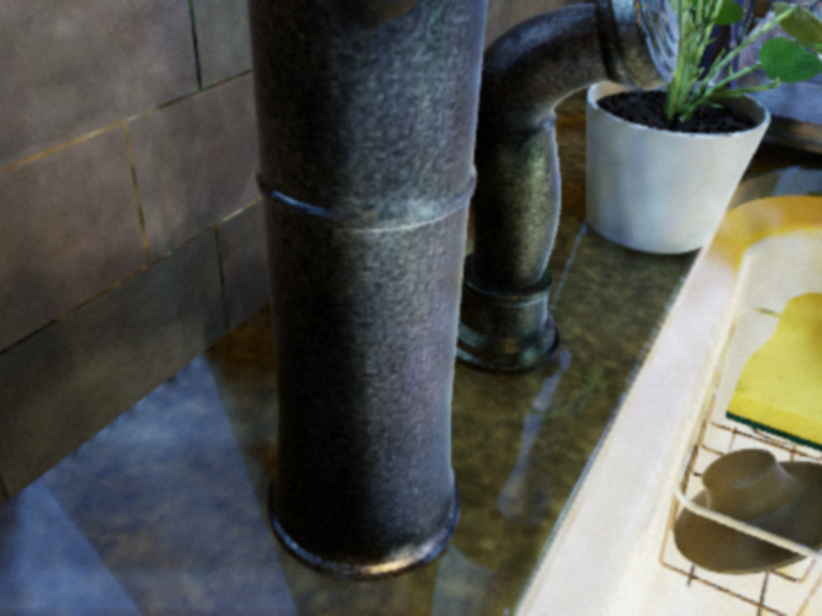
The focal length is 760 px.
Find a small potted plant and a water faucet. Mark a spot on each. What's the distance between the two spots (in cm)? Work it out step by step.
Small potted plant: pixel (711, 137), depth: about 31.0 cm
Water faucet: pixel (377, 316), depth: about 16.3 cm
Offset across the image: about 15.1 cm
Depth offset = 31.0 - 16.3 = 14.7 cm
Straight-line distance = sqrt(offset across the image^2 + depth offset^2) = sqrt(15.1^2 + 14.7^2) = 21.1 cm
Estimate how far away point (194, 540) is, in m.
0.21
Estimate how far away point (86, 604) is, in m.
0.20
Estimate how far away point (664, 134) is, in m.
0.31
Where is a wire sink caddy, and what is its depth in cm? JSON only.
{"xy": [732, 522], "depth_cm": 31.7}
